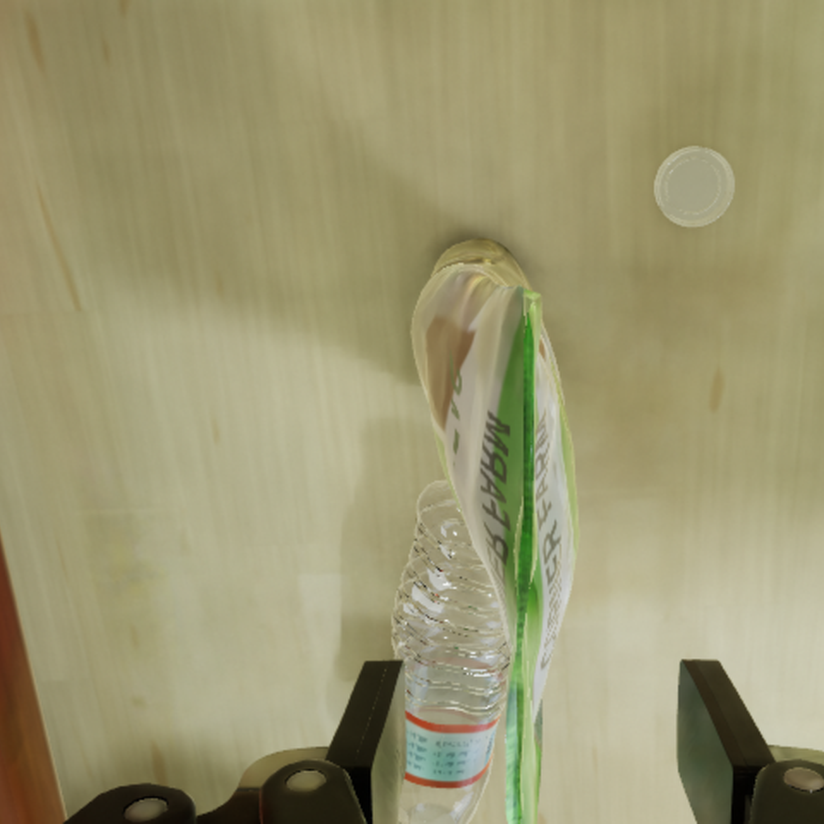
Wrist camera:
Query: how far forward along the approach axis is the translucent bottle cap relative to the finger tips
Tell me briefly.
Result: The translucent bottle cap: 205 millimeters.
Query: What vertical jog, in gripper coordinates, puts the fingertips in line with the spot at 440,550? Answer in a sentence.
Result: Shift 30 millimeters down.
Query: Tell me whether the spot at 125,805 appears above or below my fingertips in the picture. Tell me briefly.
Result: The spot at 125,805 appears below the fingertips in the picture.
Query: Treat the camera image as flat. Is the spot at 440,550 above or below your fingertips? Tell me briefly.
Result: In the camera image, the spot at 440,550 is above the fingertips.
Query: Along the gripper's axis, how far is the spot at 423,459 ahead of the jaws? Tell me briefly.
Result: Roughly 230 millimeters.
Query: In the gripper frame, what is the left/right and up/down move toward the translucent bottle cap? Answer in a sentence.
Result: Shift it 62 millimeters right and 107 millimeters up.
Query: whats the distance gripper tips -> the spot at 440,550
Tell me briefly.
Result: 191 millimeters from the fingertips.
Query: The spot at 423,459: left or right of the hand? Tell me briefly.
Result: Left, no doubt.
